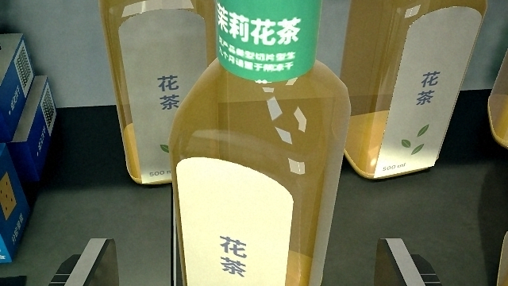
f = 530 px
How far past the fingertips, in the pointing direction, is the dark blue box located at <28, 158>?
Something like 137 millimetres.
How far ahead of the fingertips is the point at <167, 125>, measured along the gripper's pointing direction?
The point at <167, 125>: 124 millimetres.
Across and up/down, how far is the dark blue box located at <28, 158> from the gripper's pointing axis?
Go 132 millimetres to the left and 20 millimetres down.
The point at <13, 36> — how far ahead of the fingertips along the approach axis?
182 millimetres along the approach axis.
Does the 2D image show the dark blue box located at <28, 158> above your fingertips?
Yes.
